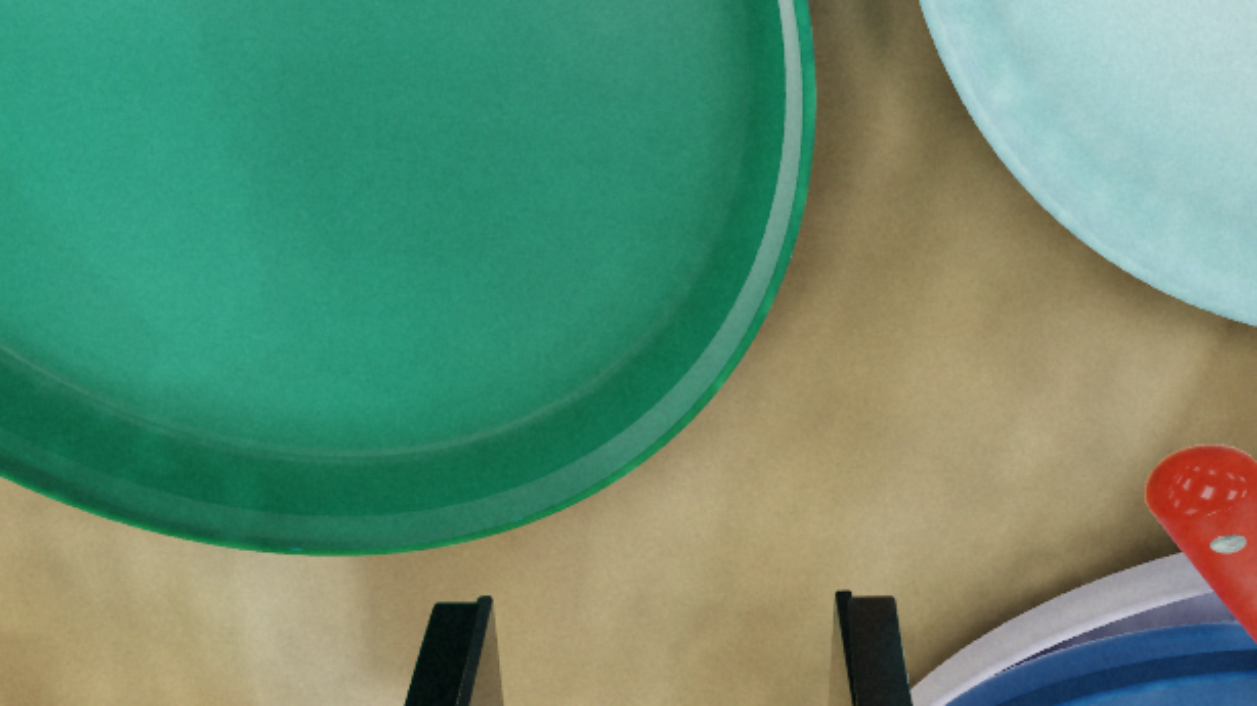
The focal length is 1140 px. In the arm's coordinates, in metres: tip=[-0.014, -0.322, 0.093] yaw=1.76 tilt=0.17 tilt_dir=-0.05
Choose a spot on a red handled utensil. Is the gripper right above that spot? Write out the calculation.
Red handled utensil: pixel (1188, 488)
Where the gripper would land: (695, 290)
Offset right in the picture ≈ 0.077 m
Offset up in the picture ≈ -0.008 m
Picture right, in the arm's axes = (cos(yaw), sin(yaw)) = (cos(1.76), sin(1.76)) = (-0.188, 0.982)
Picture up, in the arm's axes = (-sin(yaw), cos(yaw)) = (-0.982, -0.188)
Move = offset right × picture right + offset up × picture up = 0.077 × (-0.188, 0.982) + (-0.008) × (-0.982, -0.188) = (-0.007, 0.077) m
Target = tip + move = (-0.014, -0.322) + (-0.007, 0.077) = (-0.021, -0.245) m
Distance to move = √((-0.007)² + 0.077²) = 0.077 m
Lined up (within 0.02 m)? 0.077 ≥ 0.02, so no
